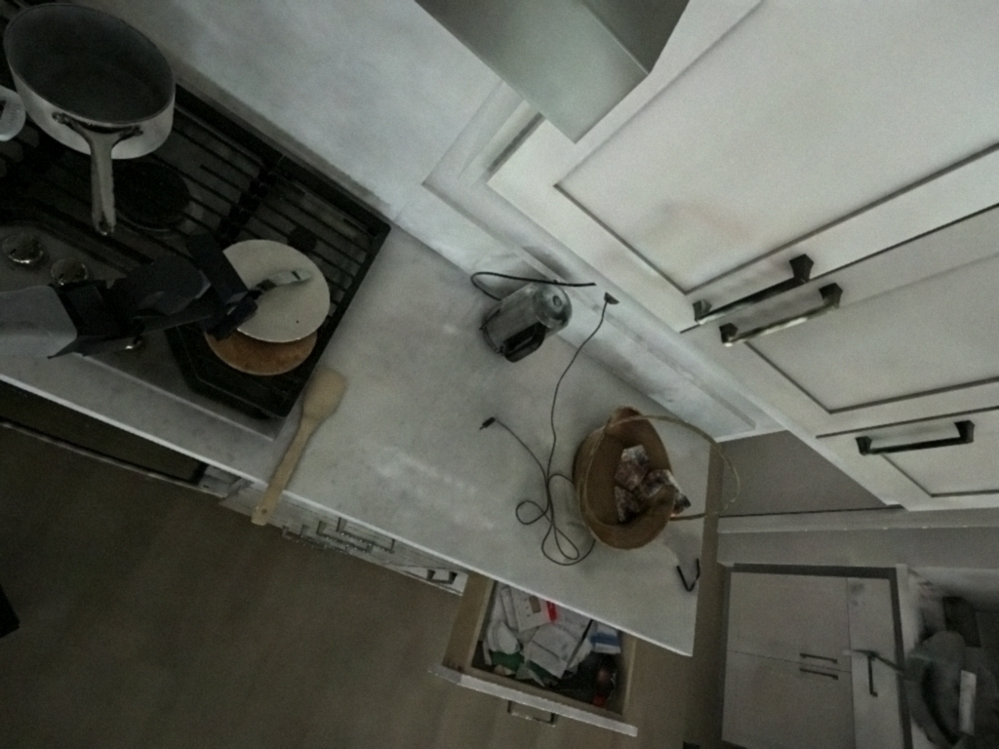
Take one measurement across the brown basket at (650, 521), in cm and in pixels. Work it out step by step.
Actual size ≈ 32.1 cm
Edge pixels: (578, 500), (713, 438)
Apparent size = √((713 - 578)² + (500 - 438)²) = 149 px
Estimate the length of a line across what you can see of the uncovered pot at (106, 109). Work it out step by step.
Actual size ≈ 20.9 cm
Edge pixels: (47, 133), (168, 63)
Apparent size = √((168 - 47)² + (133 - 63)²) = 140 px
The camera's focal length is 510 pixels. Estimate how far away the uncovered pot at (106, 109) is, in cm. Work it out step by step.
Depth = focal length · actual size / apparent size = 510 · 20.9 / 140 = 76.1 cm
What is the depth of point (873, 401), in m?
0.764
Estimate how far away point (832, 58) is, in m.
0.411
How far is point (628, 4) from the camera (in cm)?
24.8
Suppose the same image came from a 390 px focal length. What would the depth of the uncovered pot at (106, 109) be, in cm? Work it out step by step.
Depth = focal length · actual size / apparent size = 390 · 20.9 / 140 = 58.2 cm
